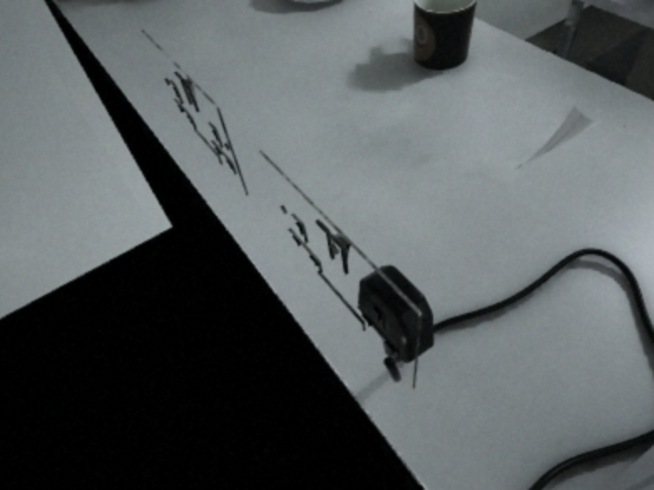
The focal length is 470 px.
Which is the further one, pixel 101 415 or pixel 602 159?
pixel 101 415

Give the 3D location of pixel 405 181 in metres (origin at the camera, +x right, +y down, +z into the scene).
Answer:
(0.100, -0.080, 0.604)

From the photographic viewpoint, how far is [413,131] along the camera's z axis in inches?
26.19

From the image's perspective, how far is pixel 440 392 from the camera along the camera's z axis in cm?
42.6

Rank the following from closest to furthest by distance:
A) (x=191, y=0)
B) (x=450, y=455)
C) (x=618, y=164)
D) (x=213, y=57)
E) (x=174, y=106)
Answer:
(x=450, y=455), (x=618, y=164), (x=174, y=106), (x=213, y=57), (x=191, y=0)

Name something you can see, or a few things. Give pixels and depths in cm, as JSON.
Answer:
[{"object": "black patterned mug", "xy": [434, 42], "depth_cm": 71.7}]

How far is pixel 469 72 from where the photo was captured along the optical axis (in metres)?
0.739

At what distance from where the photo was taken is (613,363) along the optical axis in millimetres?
425

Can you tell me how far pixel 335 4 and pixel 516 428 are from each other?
2.740ft

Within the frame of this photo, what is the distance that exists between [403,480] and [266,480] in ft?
3.192

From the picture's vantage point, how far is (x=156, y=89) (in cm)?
81.0

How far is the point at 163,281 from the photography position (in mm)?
1692

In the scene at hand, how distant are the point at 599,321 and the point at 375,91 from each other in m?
0.462

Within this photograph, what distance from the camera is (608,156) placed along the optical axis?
0.592 m

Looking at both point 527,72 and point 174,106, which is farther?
point 174,106

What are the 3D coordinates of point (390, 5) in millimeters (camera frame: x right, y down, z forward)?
(119, -447, 903)

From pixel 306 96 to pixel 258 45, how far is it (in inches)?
7.63

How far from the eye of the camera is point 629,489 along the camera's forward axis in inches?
9.01
